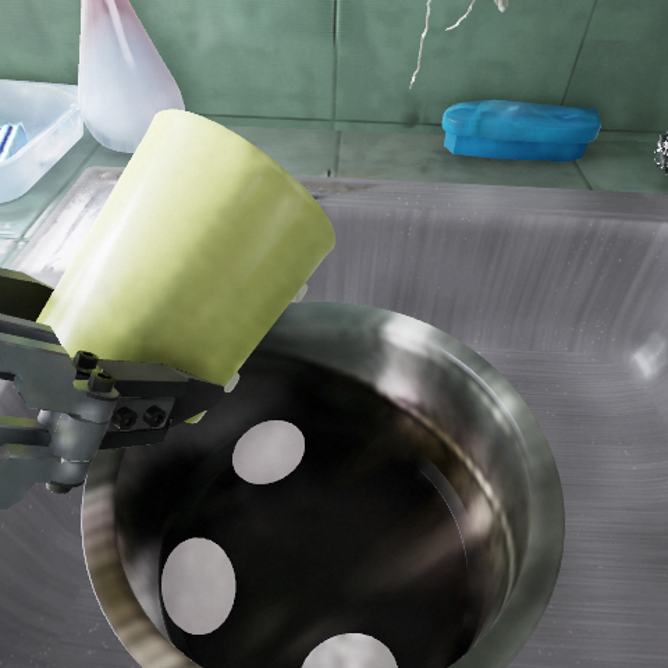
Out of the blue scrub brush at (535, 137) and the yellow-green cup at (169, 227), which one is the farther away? the blue scrub brush
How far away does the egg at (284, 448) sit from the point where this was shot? 0.354 m
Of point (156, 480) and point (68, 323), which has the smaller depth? point (68, 323)
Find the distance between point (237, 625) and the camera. 0.308 m
